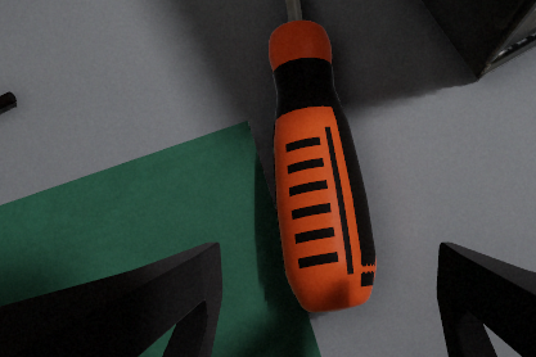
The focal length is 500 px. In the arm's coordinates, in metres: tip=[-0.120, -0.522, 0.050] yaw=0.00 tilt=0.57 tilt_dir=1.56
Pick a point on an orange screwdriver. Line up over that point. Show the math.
Orange screwdriver: pixel (323, 208)
Going straight down, the gripper lands at: (329, 267)
Offset right in the image ≈ -0.002 m
Offset up in the image ≈ 0.018 m
Image right, in the arm's axes = (cos(yaw), sin(yaw)) = (cos(0.00), sin(0.00)) = (1.000, 0.000)
Image up, in the arm's axes = (-sin(yaw), cos(yaw)) = (0.000, 1.000)
Move = offset right × image right + offset up × image up = -0.002 × (1.000, 0.000) + 0.018 × (0.000, 1.000) = (-0.002, 0.018) m
Target = tip + move = (-0.120, -0.522) + (-0.002, 0.018) = (-0.122, -0.504) m
Distance to move = √((-0.002)² + 0.018²) = 0.018 m
Lined up already (within 0.02 m)? 0.018 < 0.02, so yes
